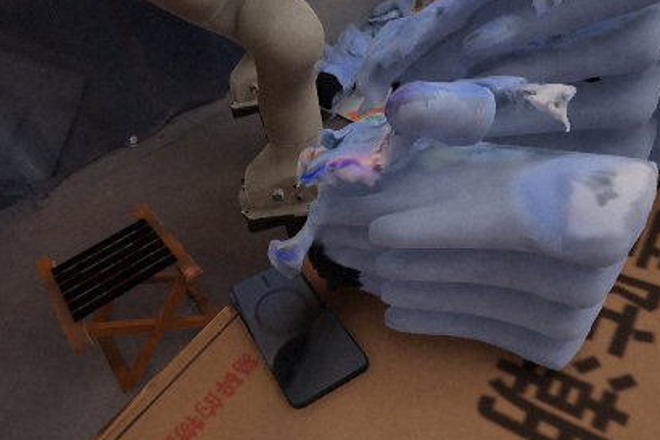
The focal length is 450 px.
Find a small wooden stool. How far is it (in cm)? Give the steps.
Location: (121, 276)
Edges: (67, 339), (178, 245)
Size in the image = √((178 − 67)² + (339 − 245)²) = 145 px
True size ≈ 26.6 cm
Depth = focal length × true size ÷ size in the image = 450 × 26.6 ÷ 145 = 82.6 cm
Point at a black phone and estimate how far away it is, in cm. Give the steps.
Location: (269, 311)
Edges: (259, 352), (331, 311)
Size in the image = √((331 − 259)² + (352 − 311)²) = 83 px
True size ≈ 7.4 cm
Depth = focal length × true size ÷ size in the image = 450 × 7.4 ÷ 83 = 40.1 cm
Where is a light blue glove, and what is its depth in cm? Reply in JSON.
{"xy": [404, 2], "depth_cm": 177.9}
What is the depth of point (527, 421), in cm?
32.6
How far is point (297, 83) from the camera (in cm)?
74.2
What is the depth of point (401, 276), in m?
0.315
